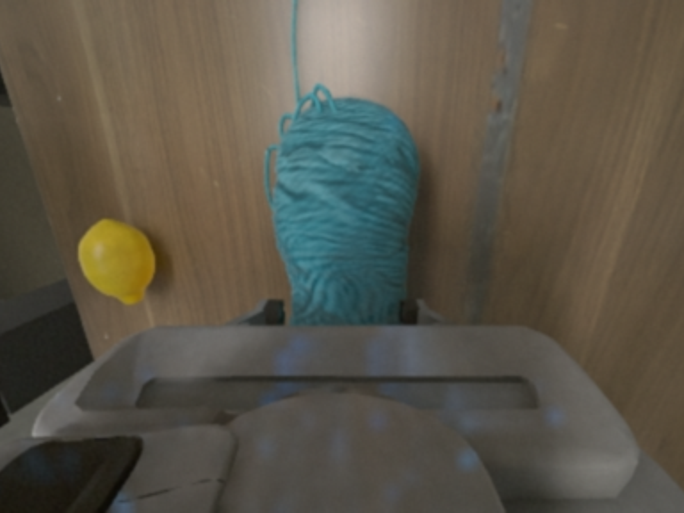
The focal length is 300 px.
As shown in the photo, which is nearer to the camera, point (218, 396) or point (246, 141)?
point (218, 396)

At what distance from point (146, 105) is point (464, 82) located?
27.6cm

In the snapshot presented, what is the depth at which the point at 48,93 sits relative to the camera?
30.3 centimetres

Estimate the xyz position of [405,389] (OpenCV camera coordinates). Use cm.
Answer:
(2.4, 5.0, 11.3)

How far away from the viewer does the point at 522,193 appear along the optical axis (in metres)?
0.23

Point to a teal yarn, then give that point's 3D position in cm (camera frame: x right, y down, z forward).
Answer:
(350,207), at (0.5, -2.6, 16.4)

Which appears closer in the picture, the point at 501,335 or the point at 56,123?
the point at 501,335

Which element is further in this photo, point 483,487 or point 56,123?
point 56,123

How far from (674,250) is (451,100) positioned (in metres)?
0.20

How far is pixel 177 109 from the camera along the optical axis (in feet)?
0.91

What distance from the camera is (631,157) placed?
21.2 centimetres

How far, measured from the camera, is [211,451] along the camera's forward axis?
0.209 ft

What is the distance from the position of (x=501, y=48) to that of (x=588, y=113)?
75 mm

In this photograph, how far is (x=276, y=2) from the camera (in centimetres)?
23.2

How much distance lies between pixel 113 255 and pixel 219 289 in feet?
0.33

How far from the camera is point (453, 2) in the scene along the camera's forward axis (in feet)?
0.68

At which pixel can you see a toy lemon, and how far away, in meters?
[130, 269], 0.294 meters

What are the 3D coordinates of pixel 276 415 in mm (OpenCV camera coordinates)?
(-15, 36, 70)

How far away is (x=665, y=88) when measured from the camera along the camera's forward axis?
197 mm
